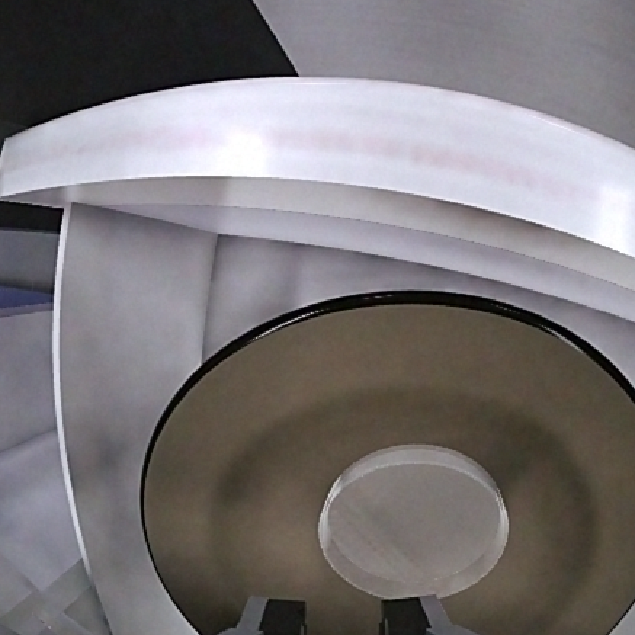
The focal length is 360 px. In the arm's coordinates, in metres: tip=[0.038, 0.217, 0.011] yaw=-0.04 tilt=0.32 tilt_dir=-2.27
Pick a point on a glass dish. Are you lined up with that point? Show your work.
Glass dish: at (459, 532)
Going straight down, the gripper lands at: (368, 508)
Error right in the picture ≈ 0.039 m
Error up in the picture ≈ -0.010 m
Picture right, in the arm's axes = (cos(yaw), sin(yaw)) = (cos(-0.04), sin(-0.04)) = (0.999, -0.040)
Picture up, in the arm's axes = (-sin(yaw), cos(yaw)) = (0.040, 0.999)
Move = error right * picture right + error up * picture up = 0.039 * (0.999, -0.040) + (-0.010) * (0.040, 0.999) = (0.039, -0.012) m
New position = tip + move = (0.038, 0.217) + (0.039, -0.012) = (0.077, 0.205) m
Length of the move = sqrt(0.039^2 + (-0.012)^2) = 0.041 m
Lined up (within 0.02 m)? 0.041 >= 0.02, so no
